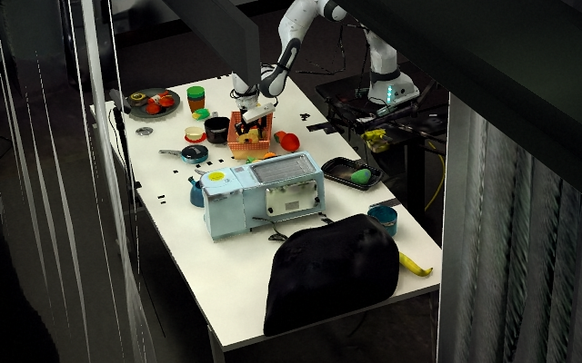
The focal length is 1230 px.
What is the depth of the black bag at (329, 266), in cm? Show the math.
Physical size ≈ 49.4 cm
Endpoints: (268, 286), (397, 246)
Size in the image = √((397 − 268)² + (286 − 246)²) = 135 px
Depth = focal length × physical size / size in the image = 1230 × 49.4 / 135 = 450.1 cm
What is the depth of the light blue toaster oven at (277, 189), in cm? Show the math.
Physical size ≈ 46.4 cm
Endpoints: (204, 207), (323, 179)
Size in the image = √((323 − 204)² + (207 − 179)²) = 122 px
Depth = focal length × physical size / size in the image = 1230 × 46.4 / 122 = 467.8 cm
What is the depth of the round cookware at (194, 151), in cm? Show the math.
Physical size ≈ 10.9 cm
Endpoints: (182, 154), (208, 149)
Size in the image = √((208 − 182)² + (154 − 149)²) = 26 px
Depth = focal length × physical size / size in the image = 1230 × 10.9 / 26 = 515.7 cm
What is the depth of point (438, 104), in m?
5.305
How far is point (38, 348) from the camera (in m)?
5.317
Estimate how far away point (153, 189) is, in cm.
493.9
